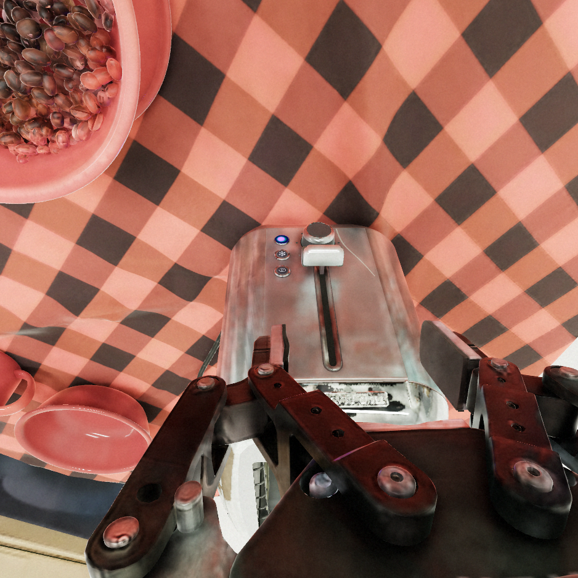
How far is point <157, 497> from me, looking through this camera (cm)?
Approx. 7.7 centimeters
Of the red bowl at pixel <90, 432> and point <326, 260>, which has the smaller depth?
Point <326, 260>
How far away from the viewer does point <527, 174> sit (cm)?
Approx. 30.1 centimeters
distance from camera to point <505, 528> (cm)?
Approx. 6.7 centimeters
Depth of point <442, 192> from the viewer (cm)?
Approx. 31.0 centimeters
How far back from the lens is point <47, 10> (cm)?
Approx. 15.8 centimeters
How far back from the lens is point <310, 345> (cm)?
Approx. 21.8 centimeters
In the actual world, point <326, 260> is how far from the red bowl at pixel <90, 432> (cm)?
Approx. 46.6 centimeters
